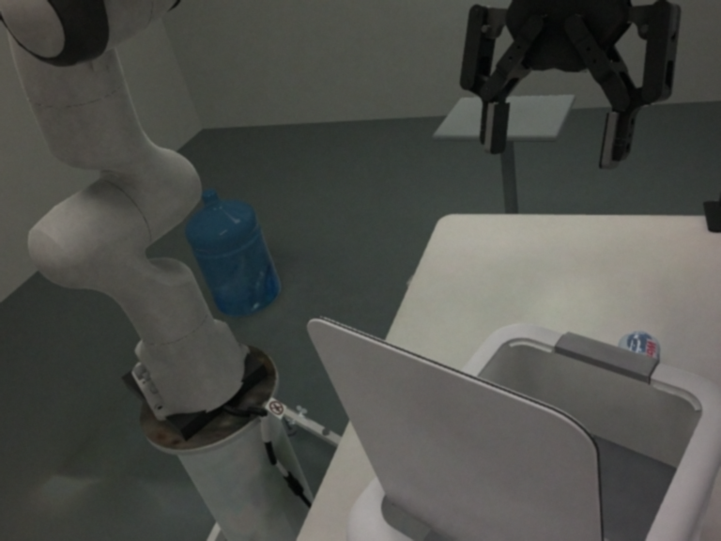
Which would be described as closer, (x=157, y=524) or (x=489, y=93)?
(x=489, y=93)

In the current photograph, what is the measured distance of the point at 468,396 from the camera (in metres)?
0.265

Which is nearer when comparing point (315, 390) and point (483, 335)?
point (483, 335)

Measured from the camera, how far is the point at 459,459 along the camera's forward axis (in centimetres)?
31.4

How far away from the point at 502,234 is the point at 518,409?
1019 millimetres

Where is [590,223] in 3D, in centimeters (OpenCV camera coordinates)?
(44.2, -9.1, 120.5)

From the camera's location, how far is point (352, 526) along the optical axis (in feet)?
1.377

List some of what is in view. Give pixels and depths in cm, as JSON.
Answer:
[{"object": "blue water jug", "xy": [250, 275], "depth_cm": 236.2}, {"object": "levelling bar", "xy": [303, 423], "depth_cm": 180.3}, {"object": "stand", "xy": [544, 116], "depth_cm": 169.0}]

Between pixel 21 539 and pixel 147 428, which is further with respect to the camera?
pixel 21 539

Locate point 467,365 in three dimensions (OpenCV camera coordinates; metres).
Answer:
(0.088, 0.078, 0.513)

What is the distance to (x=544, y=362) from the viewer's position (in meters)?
0.528

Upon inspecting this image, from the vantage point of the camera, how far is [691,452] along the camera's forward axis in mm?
409

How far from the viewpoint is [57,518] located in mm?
1848

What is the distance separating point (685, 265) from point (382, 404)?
90.5 centimetres

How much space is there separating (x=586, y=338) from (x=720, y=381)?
0.467 meters

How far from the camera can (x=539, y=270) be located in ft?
3.683

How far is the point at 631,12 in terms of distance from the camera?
39.3cm
